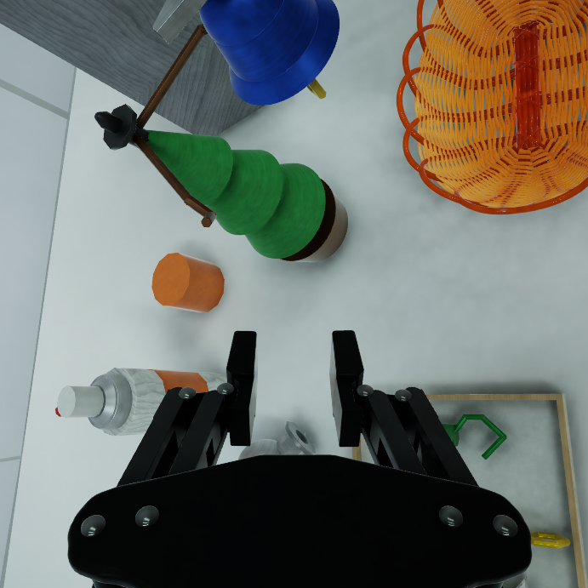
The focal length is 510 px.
(1) Order the bell located at (286, 48) and the orange basket located at (515, 191) by distance to the camera: which is closest?
Solution: the bell
(2) Tell me the distance from the viewpoint to the orange lid located at (197, 293). I need it in millimetres.
Solution: 393 mm
(3) Please report the distance between the lens and the tree located at (228, 187). I need it in millimetres.
Solution: 273 mm
